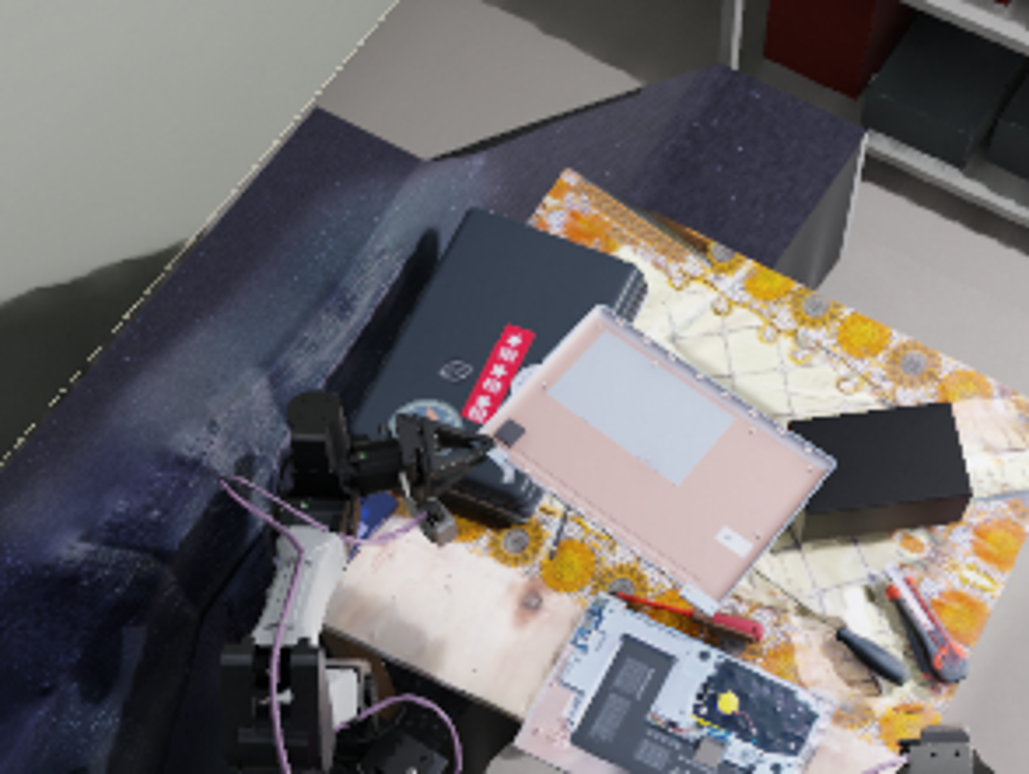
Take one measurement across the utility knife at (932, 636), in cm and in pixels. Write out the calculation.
Real size ≈ 16.3 cm
Edge pixels: (892, 563), (958, 682)
Apparent size = √((958 - 892)² + (682 - 563)²) = 136 px
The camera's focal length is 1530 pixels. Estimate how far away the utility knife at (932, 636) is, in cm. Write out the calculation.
Distance from the camera = focal length × real size / apparent size = 1530 × 16.3 / 136 = 183.4 cm
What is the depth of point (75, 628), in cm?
176.4
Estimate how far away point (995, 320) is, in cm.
302.9
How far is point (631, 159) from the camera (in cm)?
266.6
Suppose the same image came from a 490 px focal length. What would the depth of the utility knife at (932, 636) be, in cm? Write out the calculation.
Distance from the camera = focal length × real size / apparent size = 490 × 16.3 / 136 = 58.7 cm
